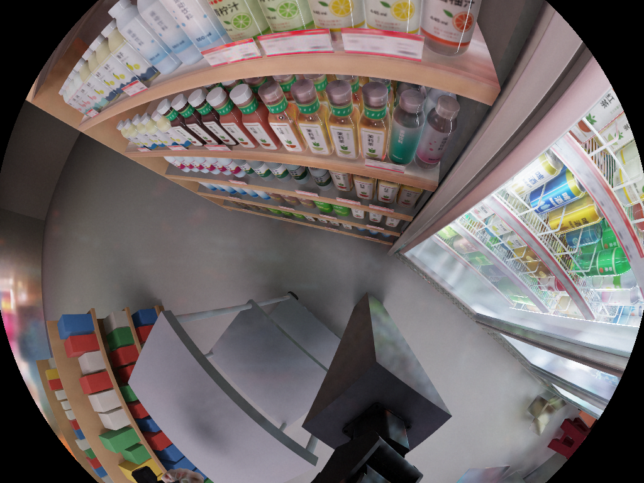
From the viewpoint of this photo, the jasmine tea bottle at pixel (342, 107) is 0.338m away.
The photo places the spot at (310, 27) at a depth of 0.200m.
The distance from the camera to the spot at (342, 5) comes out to 0.148m.
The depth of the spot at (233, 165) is 0.822m.
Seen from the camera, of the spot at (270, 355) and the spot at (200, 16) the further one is the spot at (270, 355).
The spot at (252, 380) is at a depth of 0.890m.
